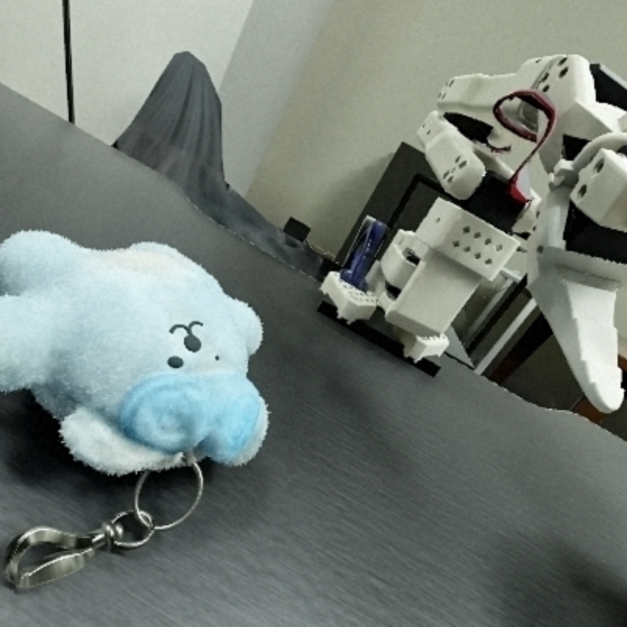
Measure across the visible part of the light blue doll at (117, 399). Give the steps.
Real size ≈ 8.6 cm
Opposite edges: (71, 242), (156, 531)
Size in the image = √((156 − 71)² + (531 − 242)²) = 301 px
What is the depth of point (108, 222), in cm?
29.2
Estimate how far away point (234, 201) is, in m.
1.24
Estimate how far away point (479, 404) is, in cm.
33.1
